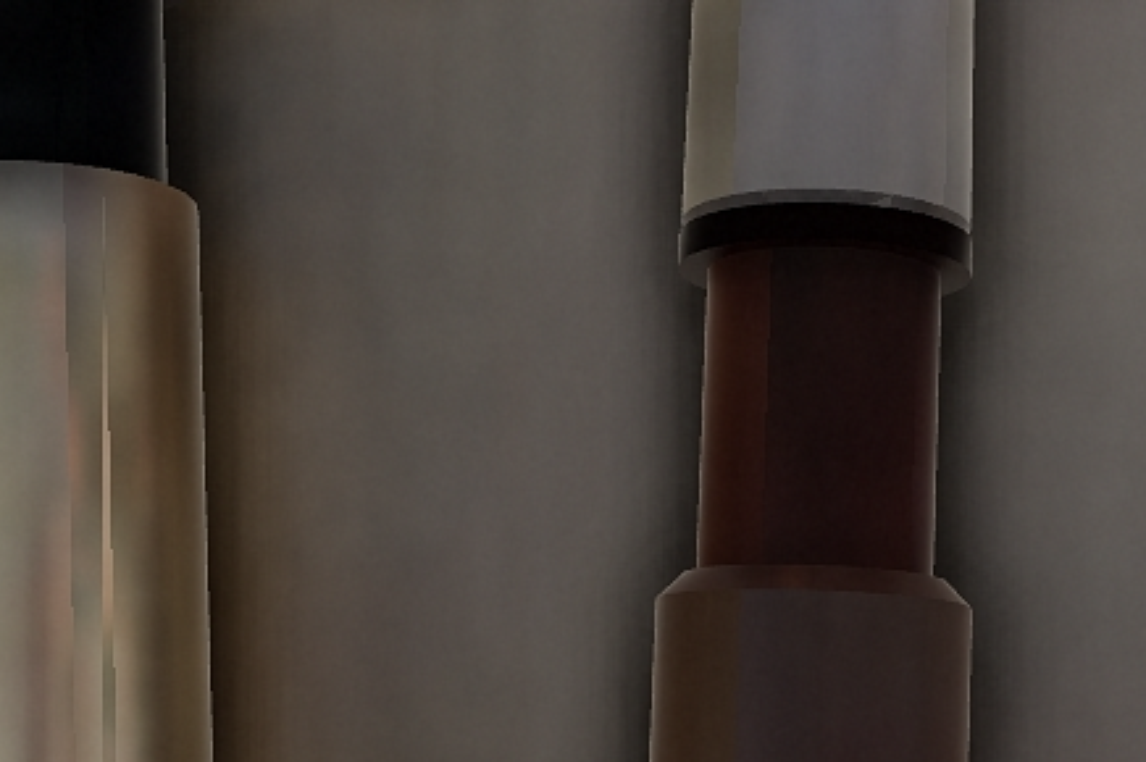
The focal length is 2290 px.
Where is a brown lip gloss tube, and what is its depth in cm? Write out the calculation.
Location: (802, 369)
Edges: (654, 665), (969, 675)
Apparent span = sqrt((969 - 654)^2 + (675 - 665)^2) = 315 px
True span: about 1.4 cm
Distance from the camera = focal length * true span / apparent span = 2290 * 1.4 / 315 = 10.2 cm
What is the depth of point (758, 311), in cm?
10.1
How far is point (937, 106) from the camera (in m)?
0.102
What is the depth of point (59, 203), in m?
0.099
